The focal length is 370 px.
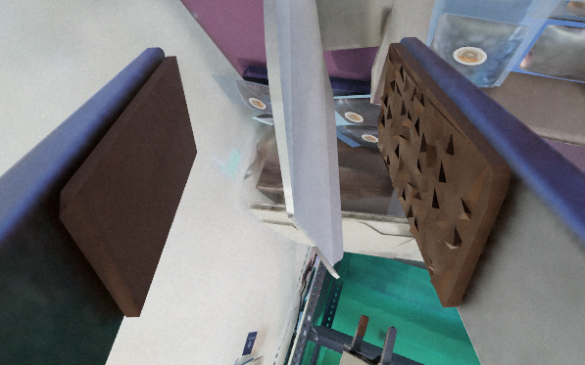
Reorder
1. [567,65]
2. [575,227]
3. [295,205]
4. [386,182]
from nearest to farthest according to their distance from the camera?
[575,227], [295,205], [567,65], [386,182]

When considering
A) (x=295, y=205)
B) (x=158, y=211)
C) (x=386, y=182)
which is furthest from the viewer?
(x=386, y=182)

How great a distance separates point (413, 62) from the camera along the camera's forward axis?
0.219 feet

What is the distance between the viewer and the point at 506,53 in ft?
1.267

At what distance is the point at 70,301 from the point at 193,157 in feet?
0.162

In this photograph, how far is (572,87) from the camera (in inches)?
17.78

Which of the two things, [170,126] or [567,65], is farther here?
[567,65]

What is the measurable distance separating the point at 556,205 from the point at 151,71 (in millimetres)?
67

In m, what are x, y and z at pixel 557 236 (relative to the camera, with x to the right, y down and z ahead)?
(0.024, 0.005, 0.033)

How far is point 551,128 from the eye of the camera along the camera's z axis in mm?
442

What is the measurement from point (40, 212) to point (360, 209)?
72.3cm

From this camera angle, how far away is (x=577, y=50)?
38.7 cm

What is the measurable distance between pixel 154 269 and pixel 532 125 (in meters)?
0.505

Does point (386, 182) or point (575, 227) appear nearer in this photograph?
point (575, 227)

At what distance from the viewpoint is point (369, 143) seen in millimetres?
774

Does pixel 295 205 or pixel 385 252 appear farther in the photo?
pixel 385 252

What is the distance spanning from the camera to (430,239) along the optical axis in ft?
0.191

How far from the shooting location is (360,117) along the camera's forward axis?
0.640 meters

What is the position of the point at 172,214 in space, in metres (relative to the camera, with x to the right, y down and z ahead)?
(-0.023, 0.006, 0.071)

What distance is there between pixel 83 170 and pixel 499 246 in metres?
0.050

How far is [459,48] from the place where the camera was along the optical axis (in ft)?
1.308

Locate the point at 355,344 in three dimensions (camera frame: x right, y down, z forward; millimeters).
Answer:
(157, 407, 920)

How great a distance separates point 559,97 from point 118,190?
54.4cm
